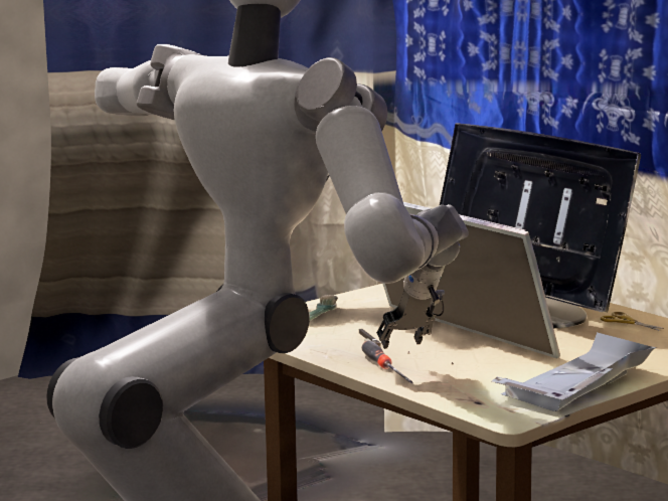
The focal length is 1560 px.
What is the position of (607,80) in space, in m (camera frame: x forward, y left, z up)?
(3.007, -0.527, 0.327)

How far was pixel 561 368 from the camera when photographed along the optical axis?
275.2cm

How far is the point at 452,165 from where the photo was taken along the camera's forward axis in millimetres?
3233

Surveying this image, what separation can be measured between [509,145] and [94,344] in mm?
1536

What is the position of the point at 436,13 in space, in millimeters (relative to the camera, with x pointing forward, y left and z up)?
(3361, -220, 511)

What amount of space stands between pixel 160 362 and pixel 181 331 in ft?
0.251

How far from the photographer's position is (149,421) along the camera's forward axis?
8.051ft

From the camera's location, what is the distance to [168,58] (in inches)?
107.08

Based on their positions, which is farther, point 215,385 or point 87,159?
point 87,159

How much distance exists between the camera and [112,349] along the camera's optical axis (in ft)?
8.143

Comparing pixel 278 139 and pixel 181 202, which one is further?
pixel 181 202

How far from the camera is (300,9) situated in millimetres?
3512

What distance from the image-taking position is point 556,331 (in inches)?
118.45

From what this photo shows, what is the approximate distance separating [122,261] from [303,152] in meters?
1.562

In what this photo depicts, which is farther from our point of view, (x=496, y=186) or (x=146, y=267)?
(x=146, y=267)

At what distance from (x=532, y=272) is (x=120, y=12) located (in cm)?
129.8

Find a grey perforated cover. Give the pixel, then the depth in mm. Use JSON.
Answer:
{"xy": [547, 387], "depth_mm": 2671}

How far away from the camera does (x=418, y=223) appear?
7.532 ft
